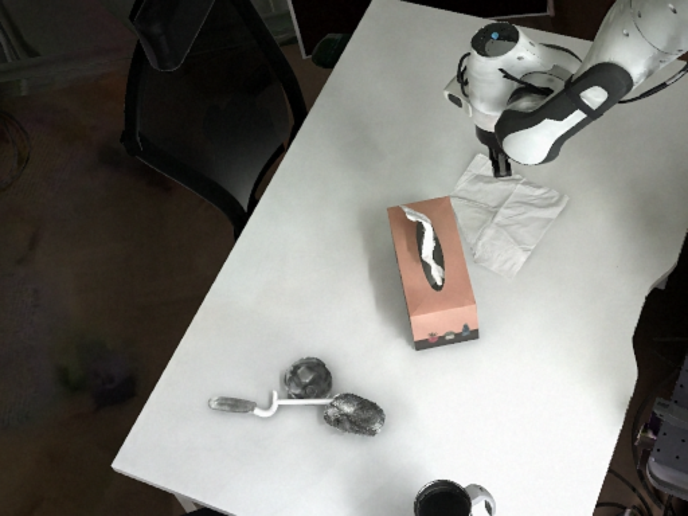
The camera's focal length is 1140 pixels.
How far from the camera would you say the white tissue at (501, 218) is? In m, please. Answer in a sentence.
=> It's roughly 2.17 metres from the lens.
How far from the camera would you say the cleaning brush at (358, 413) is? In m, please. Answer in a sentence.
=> It's roughly 1.93 metres from the lens.
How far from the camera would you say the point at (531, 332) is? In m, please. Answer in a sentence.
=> It's roughly 2.03 metres from the lens.
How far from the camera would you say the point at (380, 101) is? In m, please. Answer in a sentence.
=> It's roughly 2.37 metres from the lens.
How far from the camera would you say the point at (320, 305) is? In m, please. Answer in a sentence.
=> It's roughly 2.12 metres from the lens.
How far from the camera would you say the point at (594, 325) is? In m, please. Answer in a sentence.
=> It's roughly 2.02 metres from the lens.
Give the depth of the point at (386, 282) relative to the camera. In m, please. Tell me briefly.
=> Roughly 2.13 metres from the viewpoint.
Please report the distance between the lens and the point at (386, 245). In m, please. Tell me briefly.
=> Maybe 2.17 metres.
